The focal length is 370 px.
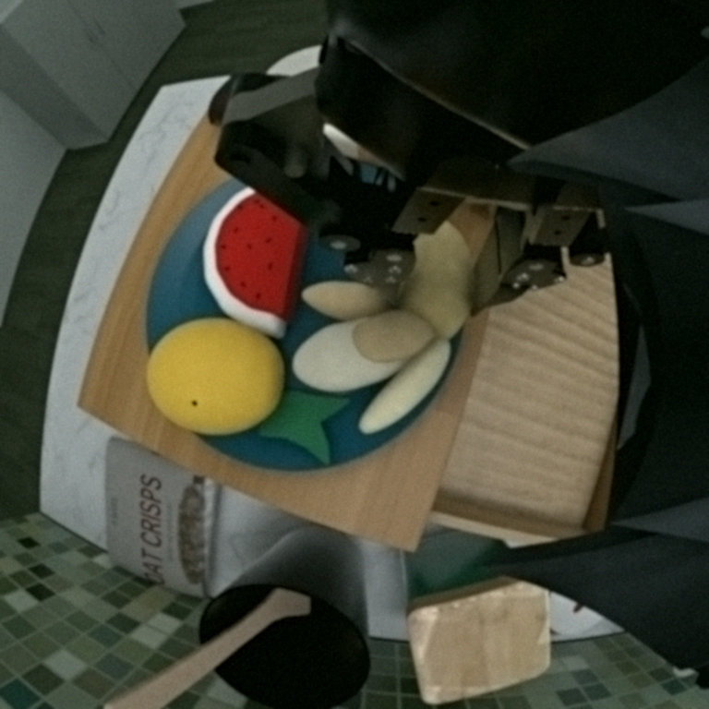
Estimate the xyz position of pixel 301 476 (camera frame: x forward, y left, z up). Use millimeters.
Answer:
(260, 39, -91)

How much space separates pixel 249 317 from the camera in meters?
0.246

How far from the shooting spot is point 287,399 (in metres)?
0.250

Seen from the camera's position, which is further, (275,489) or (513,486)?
(513,486)

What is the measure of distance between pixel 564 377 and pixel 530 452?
0.089 meters

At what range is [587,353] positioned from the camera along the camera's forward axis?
1.146ft

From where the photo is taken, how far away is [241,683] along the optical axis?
7.88 inches

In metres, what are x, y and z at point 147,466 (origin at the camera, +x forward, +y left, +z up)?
(0.374, 0.247, -0.134)

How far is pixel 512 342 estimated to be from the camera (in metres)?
0.358

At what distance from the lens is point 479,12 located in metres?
0.019

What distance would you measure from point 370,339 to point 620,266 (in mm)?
168

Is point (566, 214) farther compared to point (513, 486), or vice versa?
point (513, 486)

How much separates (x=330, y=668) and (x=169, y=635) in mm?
175

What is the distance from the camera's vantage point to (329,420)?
257 mm

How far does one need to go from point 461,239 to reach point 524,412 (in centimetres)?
23.1

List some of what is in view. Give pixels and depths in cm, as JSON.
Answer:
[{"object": "beige toy food", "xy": [330, 359], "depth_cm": 18.5}, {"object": "yellow toy lemon", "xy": [199, 364], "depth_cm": 20.5}, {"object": "wooden utensil", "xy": [209, 658], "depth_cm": 19.1}]

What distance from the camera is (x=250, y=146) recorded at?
6.5cm

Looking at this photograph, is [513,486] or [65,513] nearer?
[513,486]
